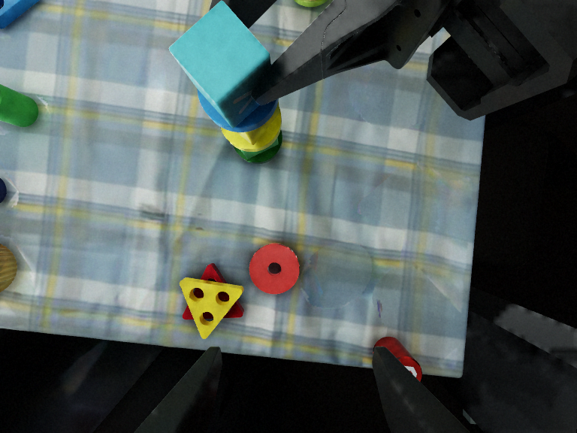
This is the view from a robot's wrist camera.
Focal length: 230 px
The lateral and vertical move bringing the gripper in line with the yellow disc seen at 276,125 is 1 cm to the left and 9 cm up.
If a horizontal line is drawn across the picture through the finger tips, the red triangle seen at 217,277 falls above it.
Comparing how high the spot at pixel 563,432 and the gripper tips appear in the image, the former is lower.
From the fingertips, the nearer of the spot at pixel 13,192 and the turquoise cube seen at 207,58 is the turquoise cube seen at 207,58.
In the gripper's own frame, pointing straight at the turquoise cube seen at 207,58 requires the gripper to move up.
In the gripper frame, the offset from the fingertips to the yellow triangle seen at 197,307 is 8 cm to the left, 5 cm down and 9 cm forward.
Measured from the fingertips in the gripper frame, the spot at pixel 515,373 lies 26 cm to the right, 18 cm down and 13 cm forward.
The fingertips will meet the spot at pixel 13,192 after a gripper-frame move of 25 cm to the left, 4 cm up and 14 cm forward.
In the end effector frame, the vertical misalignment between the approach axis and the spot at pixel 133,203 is 3 cm up.
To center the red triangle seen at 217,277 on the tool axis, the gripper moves 7 cm to the left and 3 cm down.
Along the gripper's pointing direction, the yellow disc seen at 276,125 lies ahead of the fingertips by 10 cm.
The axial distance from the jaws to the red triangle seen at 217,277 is 10 cm.
